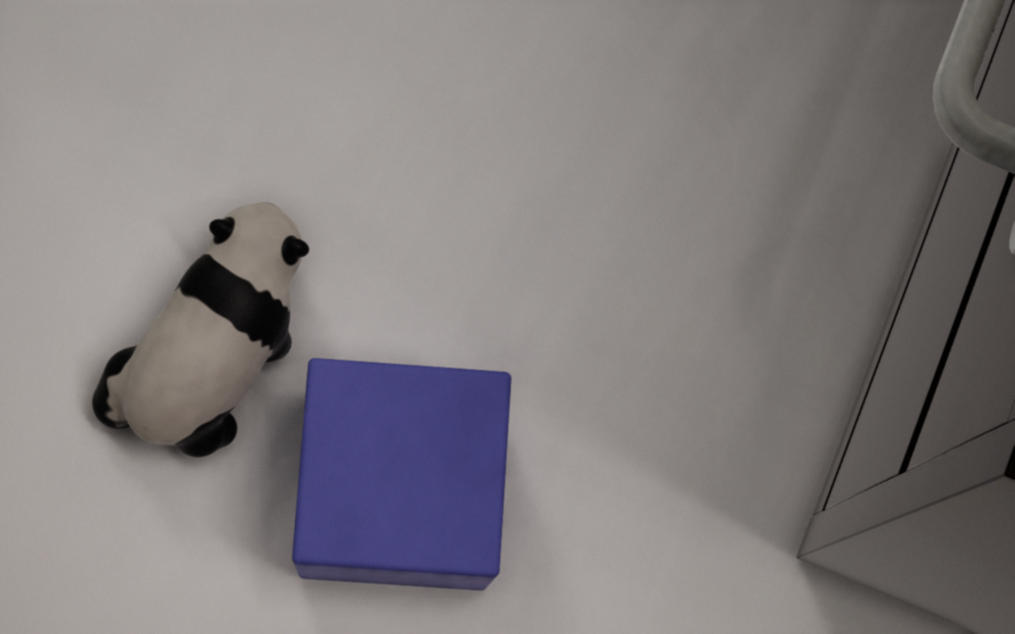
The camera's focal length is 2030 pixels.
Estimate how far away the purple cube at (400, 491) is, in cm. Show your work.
Real size ~ 6.8 cm
Edge pixels: (394, 584), (409, 364)
Size in pixels = sqrt((409 - 394)**2 + (584 - 364)**2) = 221 px
Distance from the camera = focal length * real size / size in pixels = 2030 * 6.8 / 221 = 62.5 cm
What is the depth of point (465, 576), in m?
0.584
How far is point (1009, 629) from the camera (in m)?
0.615
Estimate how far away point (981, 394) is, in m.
0.490
